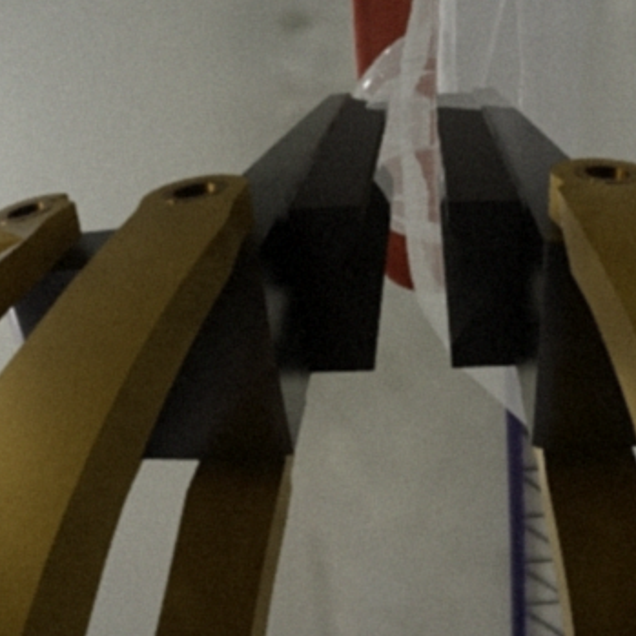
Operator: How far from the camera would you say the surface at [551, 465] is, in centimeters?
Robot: 5.9 cm
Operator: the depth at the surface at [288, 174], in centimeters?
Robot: 7.6 cm
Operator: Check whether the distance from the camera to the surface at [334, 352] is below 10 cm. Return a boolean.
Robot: True
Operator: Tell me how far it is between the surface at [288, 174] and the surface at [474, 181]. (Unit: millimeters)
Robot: 22 mm
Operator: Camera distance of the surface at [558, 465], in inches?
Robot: 2.3 in
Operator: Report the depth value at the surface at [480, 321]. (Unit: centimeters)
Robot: 7.0 cm
